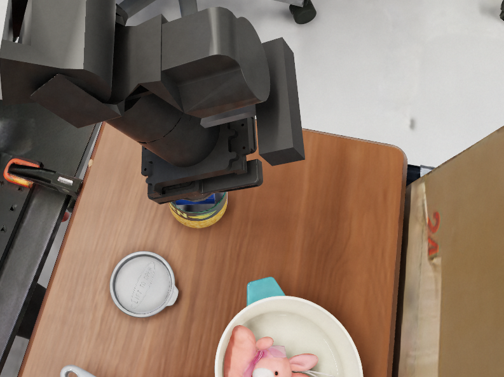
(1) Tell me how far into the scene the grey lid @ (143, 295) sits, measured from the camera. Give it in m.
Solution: 0.573
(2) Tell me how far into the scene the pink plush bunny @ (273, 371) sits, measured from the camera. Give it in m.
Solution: 0.505
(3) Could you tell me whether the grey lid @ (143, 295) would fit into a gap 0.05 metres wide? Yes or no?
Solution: no
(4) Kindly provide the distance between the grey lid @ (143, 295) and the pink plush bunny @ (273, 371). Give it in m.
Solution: 0.146
